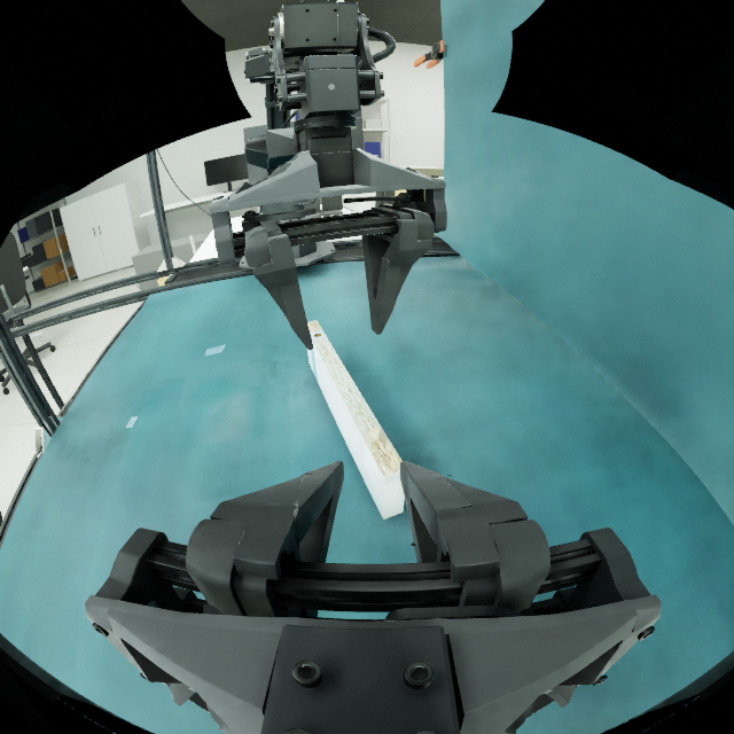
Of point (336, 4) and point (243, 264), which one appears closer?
point (336, 4)

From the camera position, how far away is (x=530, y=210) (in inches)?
18.62

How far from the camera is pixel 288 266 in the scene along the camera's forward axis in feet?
0.599

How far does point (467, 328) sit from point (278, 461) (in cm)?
31.3

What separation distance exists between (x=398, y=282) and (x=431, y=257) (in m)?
0.525

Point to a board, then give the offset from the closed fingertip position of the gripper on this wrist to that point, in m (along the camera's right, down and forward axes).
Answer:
(368, 455), offset (-0.001, 0.014, 0.068)

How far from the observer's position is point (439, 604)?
7.2cm

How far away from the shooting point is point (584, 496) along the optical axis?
0.744 feet

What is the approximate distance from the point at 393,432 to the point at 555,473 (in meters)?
0.150

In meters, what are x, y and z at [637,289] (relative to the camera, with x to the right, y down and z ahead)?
(0.315, -0.090, 0.300)

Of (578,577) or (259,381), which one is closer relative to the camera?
(578,577)

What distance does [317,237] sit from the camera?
190 mm

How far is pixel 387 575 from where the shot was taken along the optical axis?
7.8 centimetres

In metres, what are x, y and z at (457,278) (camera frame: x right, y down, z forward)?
(0.174, -0.172, 0.623)

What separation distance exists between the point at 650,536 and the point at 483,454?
171mm

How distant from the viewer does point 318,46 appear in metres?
0.133

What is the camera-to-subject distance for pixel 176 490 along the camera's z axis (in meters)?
0.246

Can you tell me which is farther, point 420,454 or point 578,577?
point 420,454
